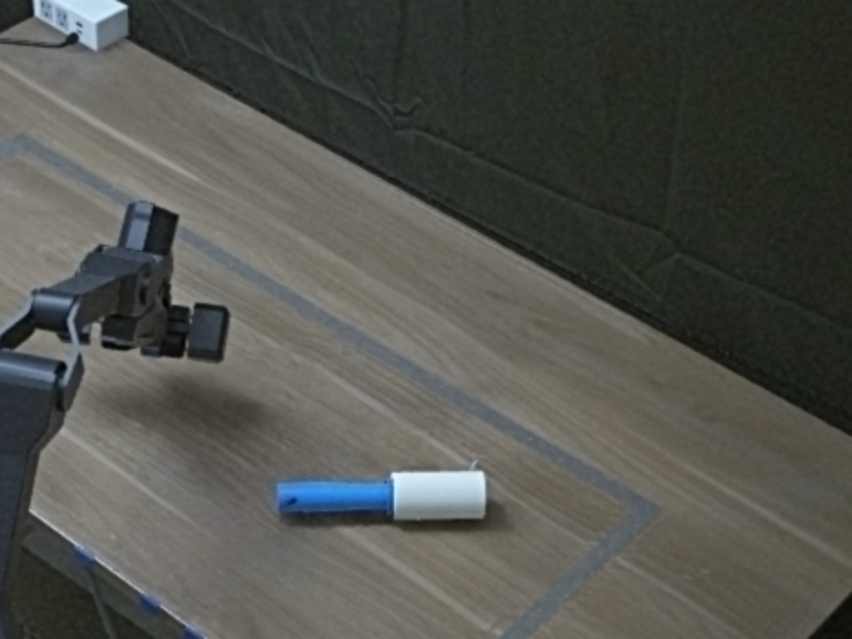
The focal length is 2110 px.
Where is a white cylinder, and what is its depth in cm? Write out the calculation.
Location: (460, 493)
Endpoints: (396, 490), (485, 488)
Size in pixels = √((485 − 396)² + (490 − 488)²) = 89 px
Actual size ≈ 9.5 cm
Depth = focal length × actual size ÷ size in pixels = 2110 × 9.5 ÷ 89 = 225.2 cm
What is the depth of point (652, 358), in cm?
247.5
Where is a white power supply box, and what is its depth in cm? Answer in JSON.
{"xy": [73, 11], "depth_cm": 293.8}
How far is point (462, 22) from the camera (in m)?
2.53
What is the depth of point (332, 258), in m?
2.61
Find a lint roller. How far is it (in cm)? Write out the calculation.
Location: (325, 497)
Endpoints: (277, 495), (395, 495)
Size in pixels = 395 − 277 = 118 px
Actual size ≈ 12.5 cm
Depth = focal length × actual size ÷ size in pixels = 2110 × 12.5 ÷ 118 = 223.5 cm
